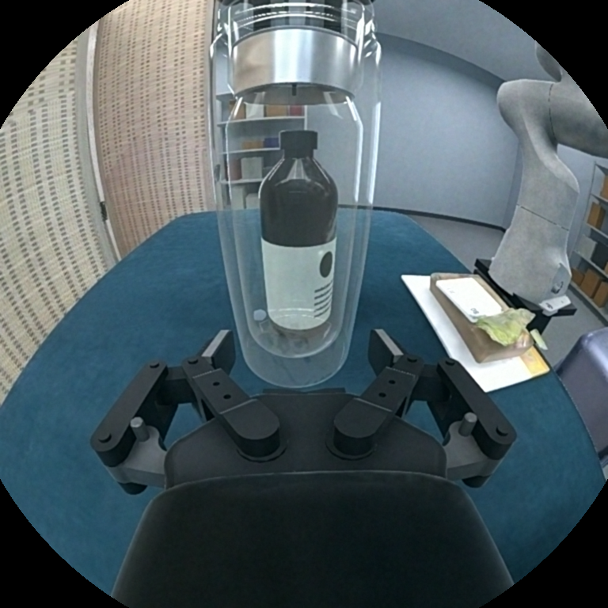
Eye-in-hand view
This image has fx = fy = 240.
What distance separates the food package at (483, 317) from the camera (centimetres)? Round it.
The depth is 21cm.

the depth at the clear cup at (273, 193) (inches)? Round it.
Maybe 3in.

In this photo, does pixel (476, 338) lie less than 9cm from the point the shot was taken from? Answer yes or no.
No

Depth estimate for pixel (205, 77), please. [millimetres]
Maybe 443mm.

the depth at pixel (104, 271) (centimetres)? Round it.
It's roughly 41cm from the lens.

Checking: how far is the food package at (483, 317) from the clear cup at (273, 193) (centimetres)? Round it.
Around 25cm, point to point.

